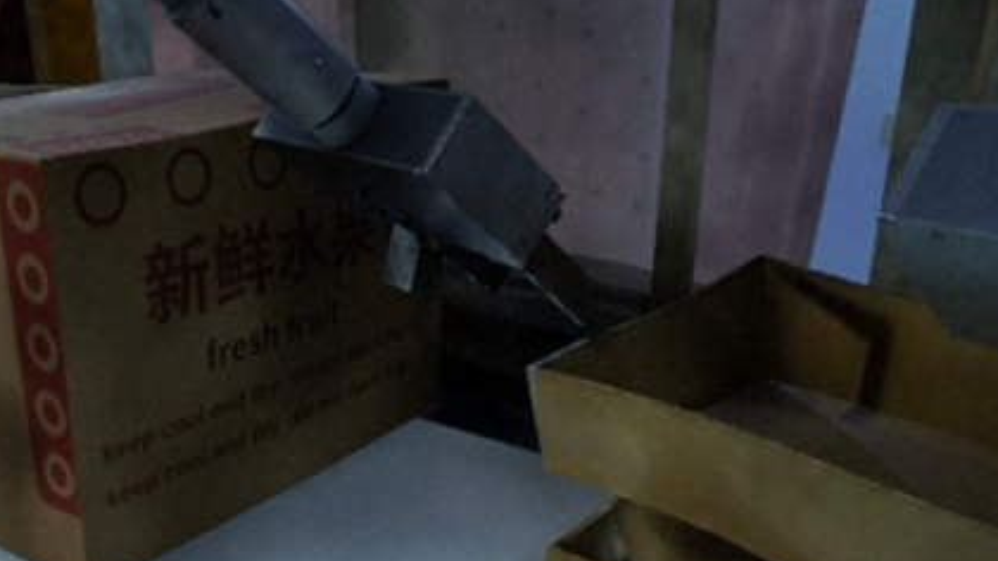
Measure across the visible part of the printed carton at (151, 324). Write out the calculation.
Physical size: about 37.5 cm
Edge pixels: (99, 83), (197, 537)
Size in the image = sqrt((197 - 99)^2 + (537 - 83)^2) = 464 px
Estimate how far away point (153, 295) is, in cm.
72.4
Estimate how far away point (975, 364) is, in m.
0.664
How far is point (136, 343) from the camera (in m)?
0.723
